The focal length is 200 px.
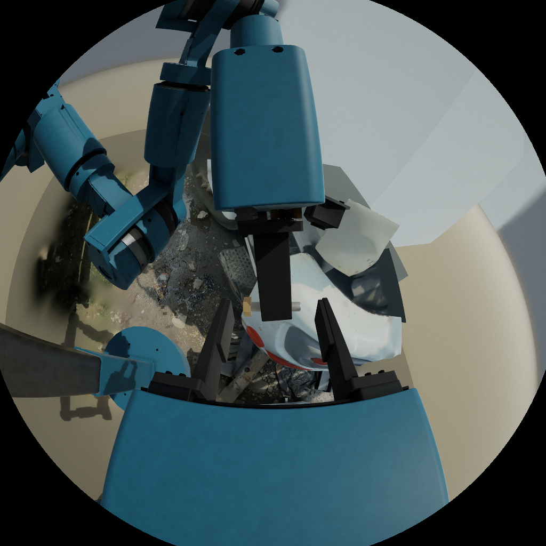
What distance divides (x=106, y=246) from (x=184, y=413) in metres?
0.181

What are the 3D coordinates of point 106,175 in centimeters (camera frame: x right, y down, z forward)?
(-21.9, -12.9, 17.6)

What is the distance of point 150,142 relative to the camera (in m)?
0.156

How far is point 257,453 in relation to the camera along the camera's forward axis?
0.050 metres

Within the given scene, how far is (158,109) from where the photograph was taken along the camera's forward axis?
0.125m

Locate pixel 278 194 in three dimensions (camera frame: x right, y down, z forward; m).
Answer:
(0.002, -0.029, 0.070)

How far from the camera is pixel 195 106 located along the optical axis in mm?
139

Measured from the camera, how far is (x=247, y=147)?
0.212ft

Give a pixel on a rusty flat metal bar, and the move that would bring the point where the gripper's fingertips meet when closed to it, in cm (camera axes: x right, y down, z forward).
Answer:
(257,358), offset (-10.3, 54.2, 110.5)

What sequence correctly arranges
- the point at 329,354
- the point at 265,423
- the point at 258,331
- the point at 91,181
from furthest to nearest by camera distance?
the point at 258,331 → the point at 91,181 → the point at 329,354 → the point at 265,423

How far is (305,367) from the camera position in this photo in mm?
564

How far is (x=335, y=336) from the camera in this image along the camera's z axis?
0.367 ft

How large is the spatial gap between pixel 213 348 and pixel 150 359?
1.137 m

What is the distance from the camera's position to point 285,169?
6.8 cm

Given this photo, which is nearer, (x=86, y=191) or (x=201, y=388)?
(x=201, y=388)

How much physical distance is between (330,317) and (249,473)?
0.102 metres

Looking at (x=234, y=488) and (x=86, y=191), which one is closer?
(x=234, y=488)

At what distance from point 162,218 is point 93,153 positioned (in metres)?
0.150
